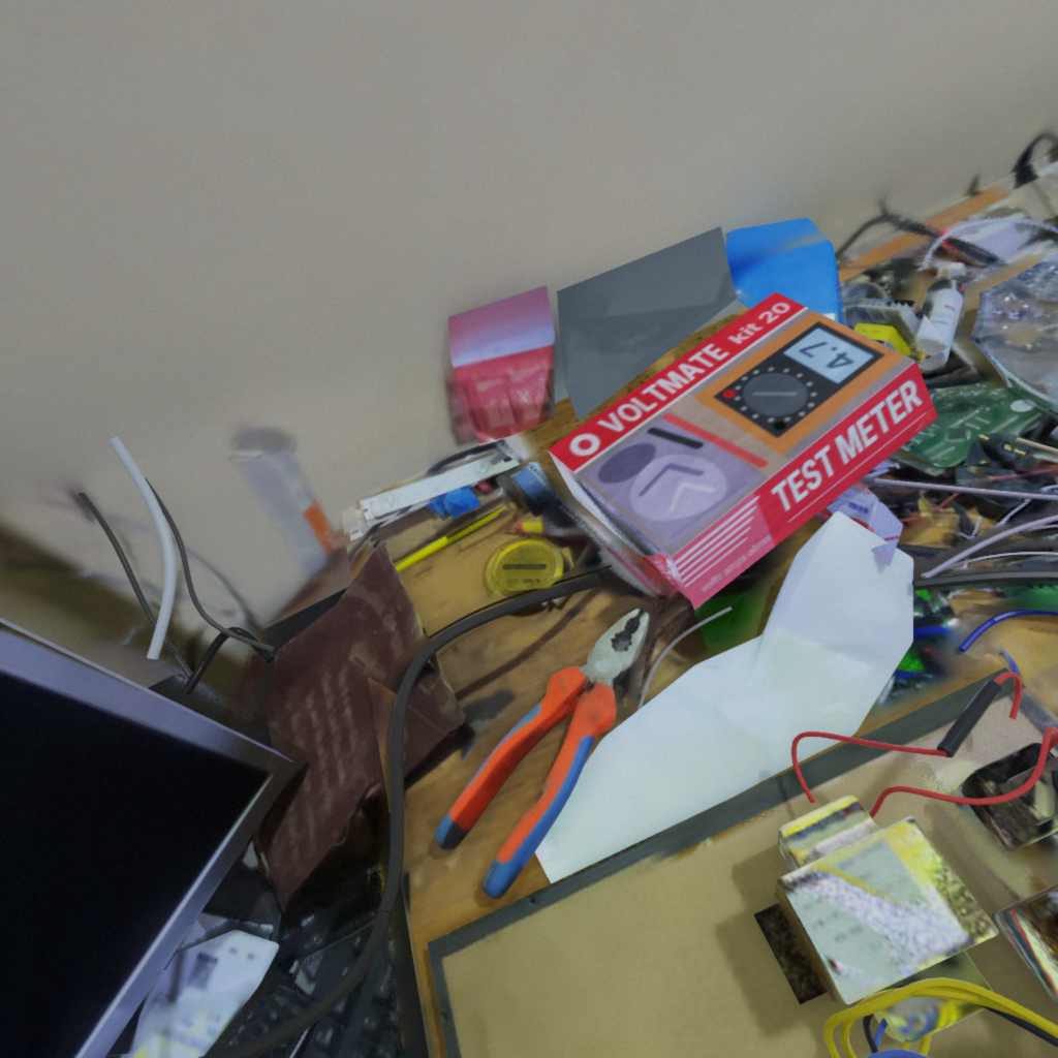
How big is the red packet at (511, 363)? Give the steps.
Actual span ≈ 10.8 cm
Edges: (491, 302), (532, 426)
Span in pixels = √((532 - 491)² + (426 - 302)²) = 131 px
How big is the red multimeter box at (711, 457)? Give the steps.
Actual span ≈ 20.4 cm
Edges: (615, 534), (865, 336)
Span in pixels = √((865 - 615)² + (534 - 336)²) = 319 px
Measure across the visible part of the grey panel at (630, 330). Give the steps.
Actual span ≈ 15.0 cm
Edges: (562, 358), (734, 289)
Span in pixels = √((734 - 562)² + (358 - 289)²) = 185 px
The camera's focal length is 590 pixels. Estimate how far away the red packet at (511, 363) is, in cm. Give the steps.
Depth = focal length · actual span / span in pixels = 590 · 10.8 / 131 = 48.6 cm
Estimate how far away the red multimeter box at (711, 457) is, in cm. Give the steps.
Depth = focal length · actual span / span in pixels = 590 · 20.4 / 319 = 37.7 cm
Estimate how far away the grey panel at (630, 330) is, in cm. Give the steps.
Depth = focal length · actual span / span in pixels = 590 · 15.0 / 185 = 47.8 cm
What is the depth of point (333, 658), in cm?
49.0
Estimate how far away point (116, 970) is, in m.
0.386
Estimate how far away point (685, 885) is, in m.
0.312
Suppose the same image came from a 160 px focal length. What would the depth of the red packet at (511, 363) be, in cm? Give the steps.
Depth = focal length · actual span / span in pixels = 160 · 10.8 / 131 = 13.2 cm
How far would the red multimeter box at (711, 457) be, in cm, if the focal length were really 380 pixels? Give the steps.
Depth = focal length · actual span / span in pixels = 380 · 20.4 / 319 = 24.3 cm
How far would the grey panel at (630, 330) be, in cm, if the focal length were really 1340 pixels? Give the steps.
Depth = focal length · actual span / span in pixels = 1340 · 15.0 / 185 = 108.6 cm
